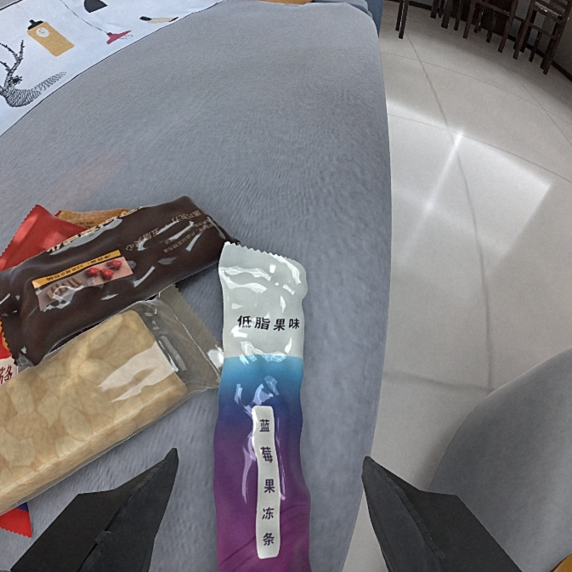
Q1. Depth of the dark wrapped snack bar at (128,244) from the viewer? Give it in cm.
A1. 11.6

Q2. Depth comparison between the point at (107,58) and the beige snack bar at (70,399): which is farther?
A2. point at (107,58)

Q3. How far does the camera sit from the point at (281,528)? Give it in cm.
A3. 7.5

